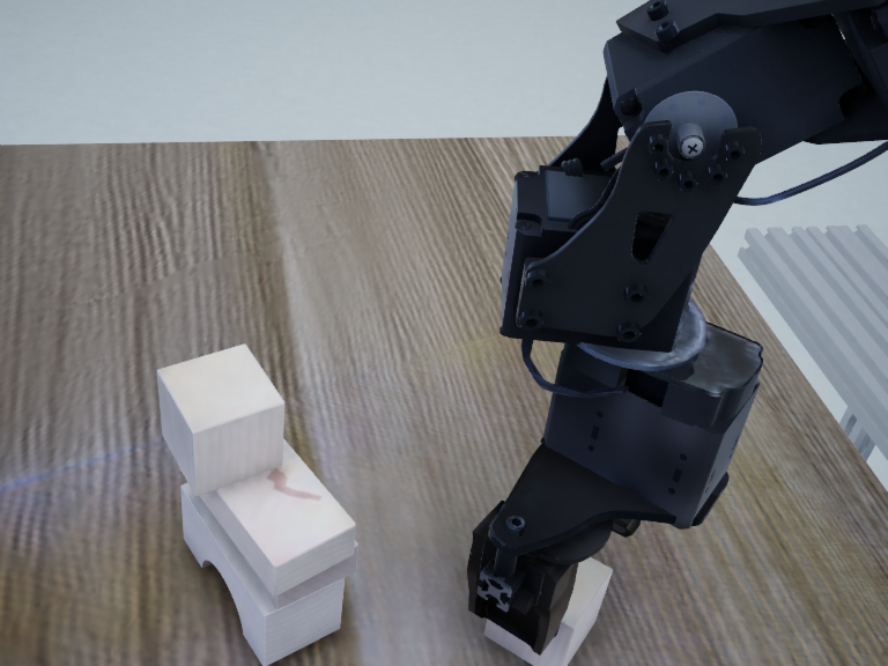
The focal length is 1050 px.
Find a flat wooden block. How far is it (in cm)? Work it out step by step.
Location: (319, 533)
Opposite edges: (252, 476), (322, 571)
Span in the image = sqrt((322 - 252)**2 + (571 - 476)**2) = 118 px
True span ~ 3.6 cm
Depth = focal length * true span / span in the image = 1050 * 3.6 / 118 = 32.0 cm
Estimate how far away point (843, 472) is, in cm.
44.6
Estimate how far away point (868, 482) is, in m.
0.44
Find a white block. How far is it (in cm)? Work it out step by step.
Location: (231, 429)
Opposite edges: (201, 357), (245, 478)
Span in the image = sqrt((245 - 201)**2 + (478 - 357)**2) = 129 px
True span ~ 4.0 cm
Depth = focal length * true span / span in the image = 1050 * 4.0 / 129 = 32.6 cm
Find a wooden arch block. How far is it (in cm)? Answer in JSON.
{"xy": [200, 528], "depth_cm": 35.5}
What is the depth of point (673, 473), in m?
0.27
